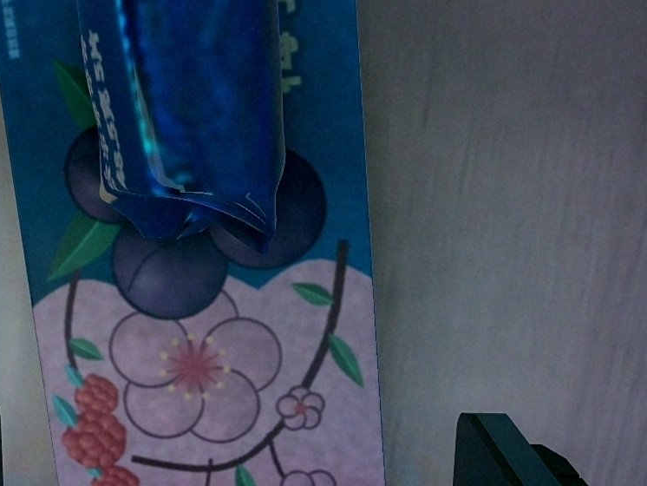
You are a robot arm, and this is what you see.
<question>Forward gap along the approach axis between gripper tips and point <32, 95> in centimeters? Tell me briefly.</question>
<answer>Roughly 8.9cm.</answer>
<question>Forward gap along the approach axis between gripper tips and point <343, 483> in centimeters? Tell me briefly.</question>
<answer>Roughly 9.1cm.</answer>
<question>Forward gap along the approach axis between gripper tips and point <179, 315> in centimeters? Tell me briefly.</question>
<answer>Roughly 9.0cm.</answer>
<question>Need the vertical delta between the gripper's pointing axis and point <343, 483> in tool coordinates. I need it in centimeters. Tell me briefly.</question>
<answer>About 5.1cm down.</answer>
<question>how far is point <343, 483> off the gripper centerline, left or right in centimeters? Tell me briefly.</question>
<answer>About 3.2cm to the right, I think.</answer>
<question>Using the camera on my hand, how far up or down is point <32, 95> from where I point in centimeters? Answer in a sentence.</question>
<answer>It's 5.6cm up.</answer>
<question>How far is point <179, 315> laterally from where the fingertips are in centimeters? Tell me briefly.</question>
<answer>Estimate: 1.3cm to the left.</answer>
